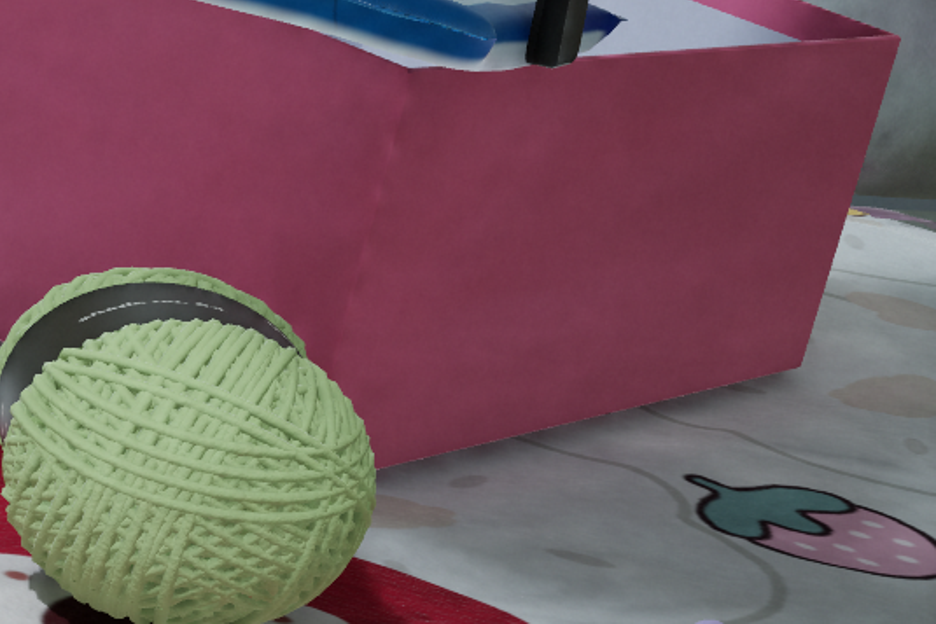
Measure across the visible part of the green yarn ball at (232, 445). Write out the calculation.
True span: about 7.8 cm
Edges: (1, 445), (370, 445)
Apparent span = 370 - 1 = 369 px
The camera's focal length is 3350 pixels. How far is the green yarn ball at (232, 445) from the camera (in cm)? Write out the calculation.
Depth = focal length * true span / apparent span = 3350 * 7.8 / 369 = 70.8 cm
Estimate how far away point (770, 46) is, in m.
0.984
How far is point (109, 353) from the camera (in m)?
0.700
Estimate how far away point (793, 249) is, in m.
1.047
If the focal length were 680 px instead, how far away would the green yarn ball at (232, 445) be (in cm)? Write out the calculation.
Depth = focal length * true span / apparent span = 680 * 7.8 / 369 = 14.4 cm
